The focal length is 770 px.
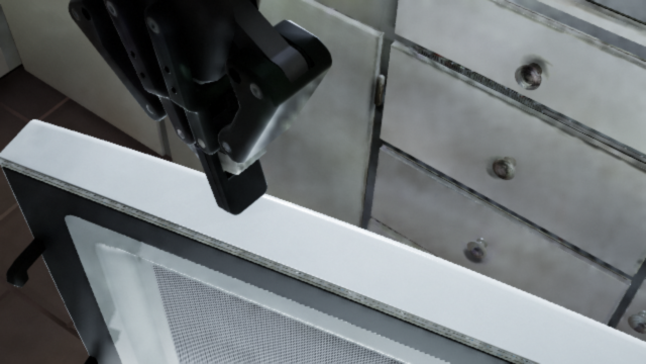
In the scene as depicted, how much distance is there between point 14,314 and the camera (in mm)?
1534

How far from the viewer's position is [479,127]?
41.19 inches

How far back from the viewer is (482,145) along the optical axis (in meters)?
1.064

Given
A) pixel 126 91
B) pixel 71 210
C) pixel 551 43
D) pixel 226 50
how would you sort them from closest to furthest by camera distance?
pixel 226 50
pixel 71 210
pixel 551 43
pixel 126 91

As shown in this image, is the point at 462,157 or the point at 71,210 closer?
the point at 71,210

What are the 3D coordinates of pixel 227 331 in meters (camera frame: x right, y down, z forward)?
(-0.057, 0.089, 0.462)

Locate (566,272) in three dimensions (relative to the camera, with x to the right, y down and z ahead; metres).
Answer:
(0.356, 0.132, 1.123)

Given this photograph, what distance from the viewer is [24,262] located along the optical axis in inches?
17.15

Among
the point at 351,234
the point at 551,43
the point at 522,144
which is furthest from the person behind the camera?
the point at 522,144

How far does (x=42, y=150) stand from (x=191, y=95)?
161 mm

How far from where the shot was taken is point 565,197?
3.375 feet

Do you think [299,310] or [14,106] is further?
[14,106]

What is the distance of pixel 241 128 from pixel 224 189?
58mm

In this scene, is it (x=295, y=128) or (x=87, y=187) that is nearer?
(x=87, y=187)

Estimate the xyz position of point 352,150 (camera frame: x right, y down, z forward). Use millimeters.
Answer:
(49, -52, 1261)

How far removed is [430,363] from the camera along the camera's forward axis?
0.366 metres

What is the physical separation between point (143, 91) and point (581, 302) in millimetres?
976

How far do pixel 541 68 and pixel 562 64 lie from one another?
29 mm

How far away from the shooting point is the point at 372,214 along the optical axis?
1345mm

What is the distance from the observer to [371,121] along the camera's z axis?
119.1cm

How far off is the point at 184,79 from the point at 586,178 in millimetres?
812

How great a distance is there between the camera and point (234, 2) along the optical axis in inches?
9.66

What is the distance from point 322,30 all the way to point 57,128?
0.748m
